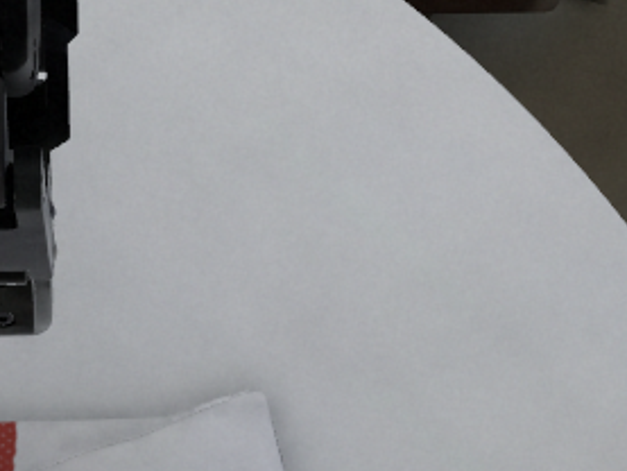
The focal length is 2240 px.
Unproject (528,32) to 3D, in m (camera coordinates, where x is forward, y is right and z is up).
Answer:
(1.818, 0.173, 0.163)

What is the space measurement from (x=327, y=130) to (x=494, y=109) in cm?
5.7

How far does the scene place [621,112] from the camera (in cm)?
176.8

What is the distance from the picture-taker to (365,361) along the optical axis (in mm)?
674

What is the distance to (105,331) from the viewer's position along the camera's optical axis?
67.4cm

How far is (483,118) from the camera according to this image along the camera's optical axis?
0.741 m

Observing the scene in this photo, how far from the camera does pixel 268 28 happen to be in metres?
0.760

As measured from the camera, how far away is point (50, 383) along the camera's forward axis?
0.661 meters

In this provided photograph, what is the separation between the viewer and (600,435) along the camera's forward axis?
2.176ft

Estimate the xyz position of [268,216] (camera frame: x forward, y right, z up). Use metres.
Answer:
(0.708, -0.014, 0.006)

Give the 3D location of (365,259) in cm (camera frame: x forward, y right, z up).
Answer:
(69.9, 1.6, -0.7)

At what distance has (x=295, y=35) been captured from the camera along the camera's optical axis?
75.9cm

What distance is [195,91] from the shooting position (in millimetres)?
740
